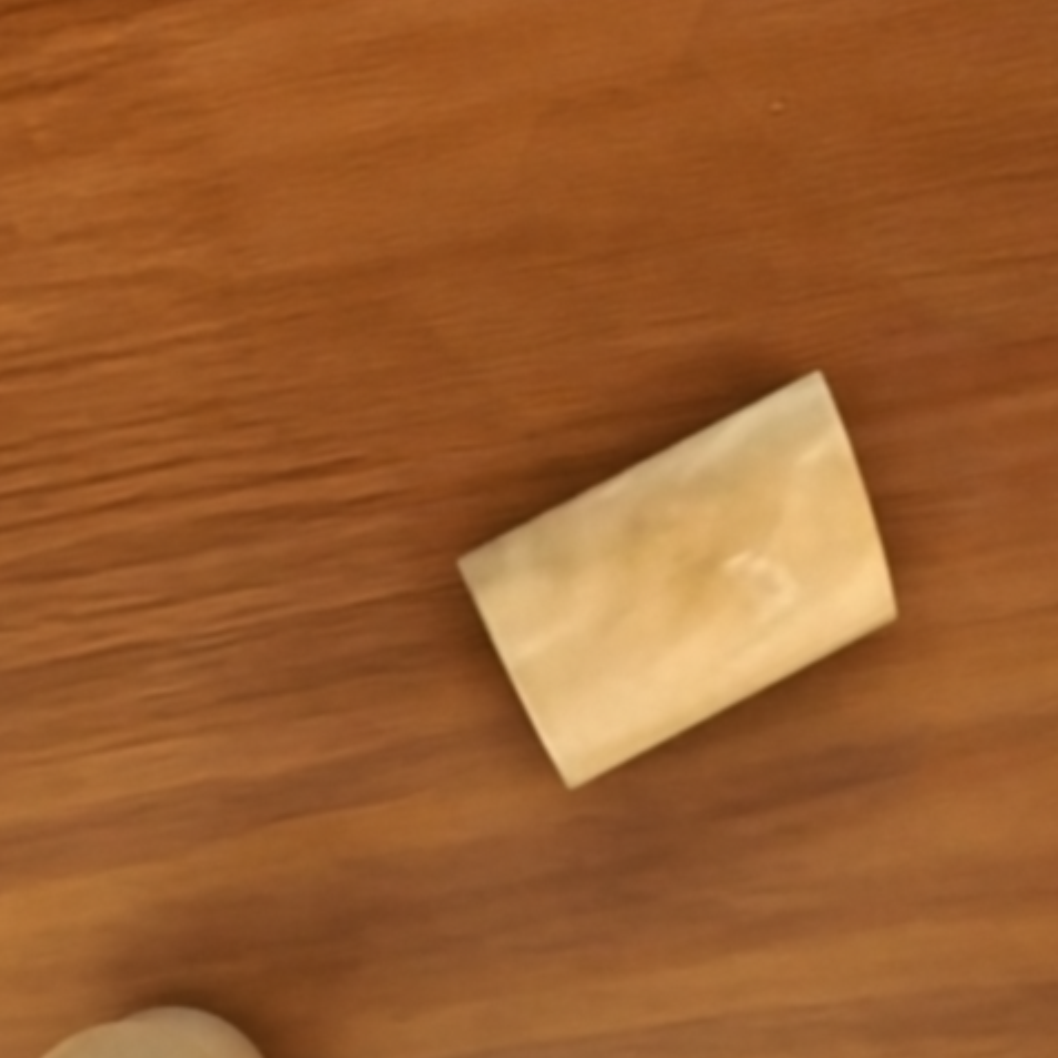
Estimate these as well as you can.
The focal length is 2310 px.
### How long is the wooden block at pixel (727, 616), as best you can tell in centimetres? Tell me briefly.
A ruler laid along the wooden block at pixel (727, 616) would read about 4.9 cm.

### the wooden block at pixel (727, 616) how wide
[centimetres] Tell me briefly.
The wooden block at pixel (727, 616) is roughly 3.2 cm across.

